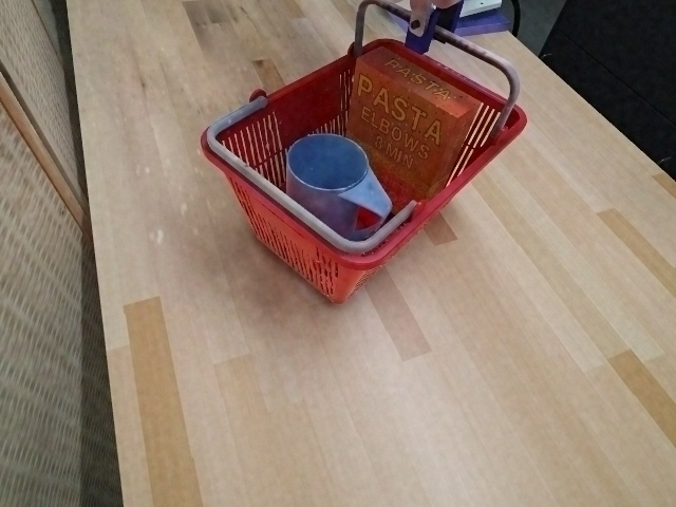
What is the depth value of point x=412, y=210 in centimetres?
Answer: 33.3
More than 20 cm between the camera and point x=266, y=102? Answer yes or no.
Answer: Yes
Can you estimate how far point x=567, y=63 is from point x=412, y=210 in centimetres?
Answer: 88.3
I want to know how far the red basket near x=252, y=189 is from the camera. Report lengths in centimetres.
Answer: 34.5
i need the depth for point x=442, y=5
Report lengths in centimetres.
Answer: 29.1
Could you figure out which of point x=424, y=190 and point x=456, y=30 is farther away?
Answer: point x=456, y=30
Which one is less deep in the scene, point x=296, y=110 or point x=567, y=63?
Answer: point x=296, y=110
